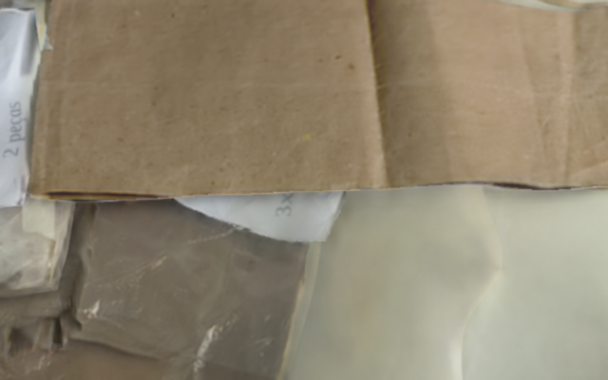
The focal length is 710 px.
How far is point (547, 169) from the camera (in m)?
0.458
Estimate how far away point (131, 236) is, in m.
0.418
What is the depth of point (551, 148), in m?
0.463
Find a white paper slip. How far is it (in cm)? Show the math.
Position in the image: (294, 214)
Opposite edges: (260, 193), (261, 235)
Apparent size = √((261 − 260)² + (235 − 193)²) = 42 px
Real size ≈ 2.7 cm
Distance from the camera = focal length × real size / apparent size = 710 × 2.7 / 42 = 45.6 cm
